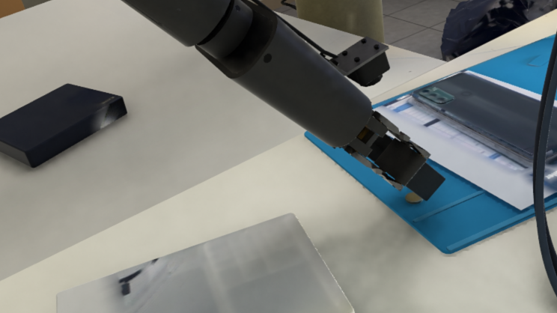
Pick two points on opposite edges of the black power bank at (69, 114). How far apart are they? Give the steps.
True span ≈ 16.5 cm
Endpoints: (0, 151), (111, 93)
Apparent span = √((111 - 0)² + (151 - 93)²) = 125 px
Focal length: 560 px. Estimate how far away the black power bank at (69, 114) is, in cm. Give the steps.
Distance from the camera = focal length × true span / apparent span = 560 × 16.5 / 125 = 73.9 cm
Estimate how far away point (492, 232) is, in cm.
41.8
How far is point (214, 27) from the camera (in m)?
0.320
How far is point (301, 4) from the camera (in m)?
1.024
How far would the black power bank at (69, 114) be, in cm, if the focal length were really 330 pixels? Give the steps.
Distance from the camera = focal length × true span / apparent span = 330 × 16.5 / 125 = 43.6 cm
